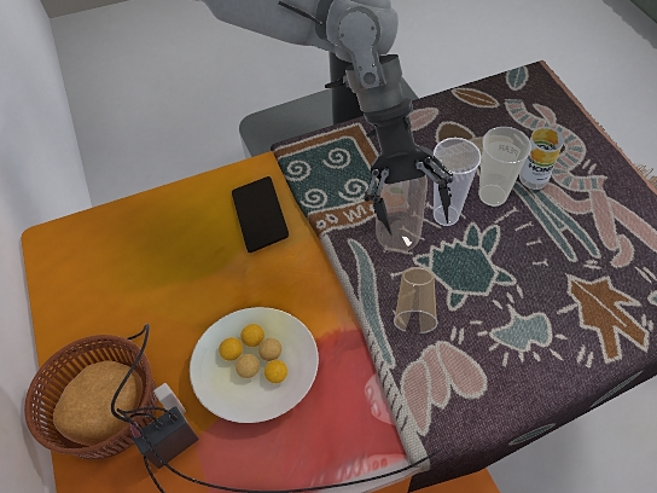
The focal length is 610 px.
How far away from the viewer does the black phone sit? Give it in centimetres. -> 116.9
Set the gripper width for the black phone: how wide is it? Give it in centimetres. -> 7.9
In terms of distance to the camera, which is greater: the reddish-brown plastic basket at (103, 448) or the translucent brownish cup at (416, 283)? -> translucent brownish cup
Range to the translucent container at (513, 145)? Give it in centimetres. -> 112.5
